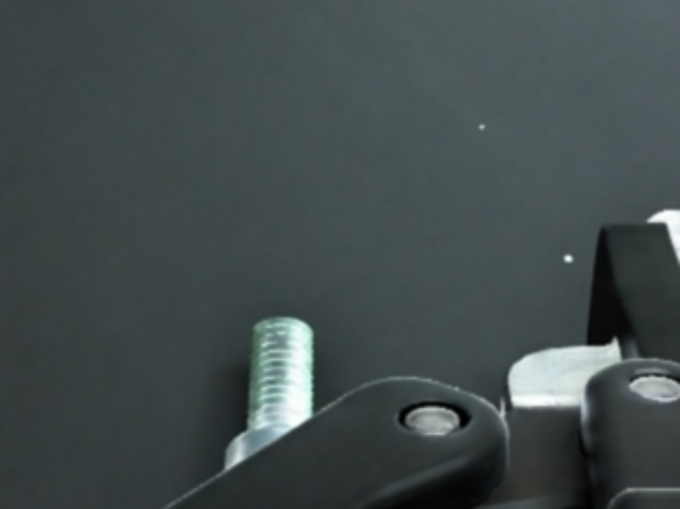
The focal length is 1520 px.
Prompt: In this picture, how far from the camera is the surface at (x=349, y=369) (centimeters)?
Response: 19.1 centimeters

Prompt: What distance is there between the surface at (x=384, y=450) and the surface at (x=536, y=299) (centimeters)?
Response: 8.4 centimeters

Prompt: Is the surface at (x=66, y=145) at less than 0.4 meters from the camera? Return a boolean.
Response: true

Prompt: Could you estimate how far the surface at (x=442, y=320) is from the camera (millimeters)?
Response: 194 millimeters

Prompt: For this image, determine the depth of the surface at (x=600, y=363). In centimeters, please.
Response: 13.9 centimeters

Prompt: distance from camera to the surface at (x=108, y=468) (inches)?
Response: 7.3 inches

